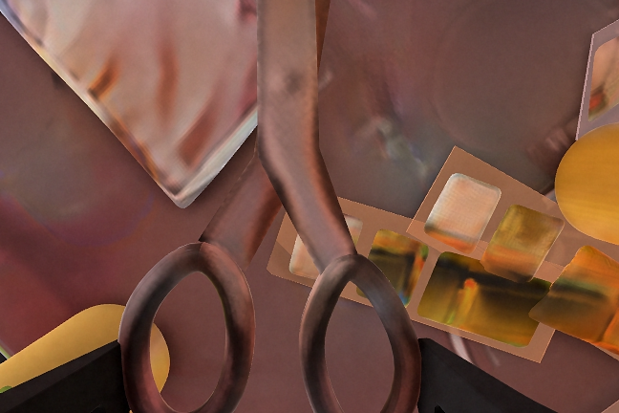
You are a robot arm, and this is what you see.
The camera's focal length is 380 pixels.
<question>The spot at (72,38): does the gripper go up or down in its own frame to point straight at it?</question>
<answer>Move the gripper up.</answer>
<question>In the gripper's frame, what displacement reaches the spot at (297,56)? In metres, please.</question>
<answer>Move the gripper 0.006 metres to the right, 0.069 metres up and 0.006 metres forward.</answer>
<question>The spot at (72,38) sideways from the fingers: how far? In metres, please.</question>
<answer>0.109 metres to the left, roughly.</answer>
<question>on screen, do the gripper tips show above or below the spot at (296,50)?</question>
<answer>In the picture, the gripper tips are below the spot at (296,50).</answer>
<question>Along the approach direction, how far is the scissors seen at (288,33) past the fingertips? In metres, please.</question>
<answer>Approximately 0.007 metres.</answer>
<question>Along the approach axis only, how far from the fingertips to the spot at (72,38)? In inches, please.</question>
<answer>Approx. 5.1 inches.</answer>
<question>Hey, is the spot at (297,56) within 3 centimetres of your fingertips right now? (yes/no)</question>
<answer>No.</answer>
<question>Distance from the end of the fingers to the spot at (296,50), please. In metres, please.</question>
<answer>That's about 0.071 metres.</answer>
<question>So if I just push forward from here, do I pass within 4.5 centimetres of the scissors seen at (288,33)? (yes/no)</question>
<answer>No.</answer>
